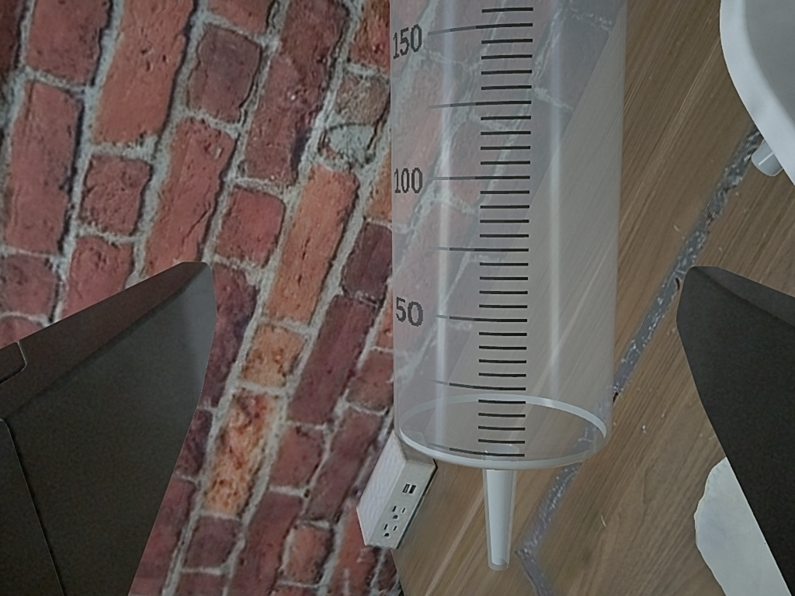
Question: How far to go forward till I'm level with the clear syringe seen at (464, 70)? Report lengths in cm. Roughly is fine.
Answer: 4cm more.

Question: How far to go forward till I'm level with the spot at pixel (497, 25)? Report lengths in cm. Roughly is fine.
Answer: 4cm more.

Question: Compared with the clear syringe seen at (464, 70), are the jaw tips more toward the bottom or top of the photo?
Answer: The jaw tips are closer to the bottom edge than the clear syringe seen at (464, 70).

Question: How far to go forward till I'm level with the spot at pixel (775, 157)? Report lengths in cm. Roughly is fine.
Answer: 17cm more.

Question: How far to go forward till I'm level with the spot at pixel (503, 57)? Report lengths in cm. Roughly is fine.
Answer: 3cm more.

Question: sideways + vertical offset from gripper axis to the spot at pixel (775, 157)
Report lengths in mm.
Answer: Move 139mm right and 34mm down.

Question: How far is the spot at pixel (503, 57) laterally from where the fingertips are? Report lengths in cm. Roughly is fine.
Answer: I'd say 1cm right.

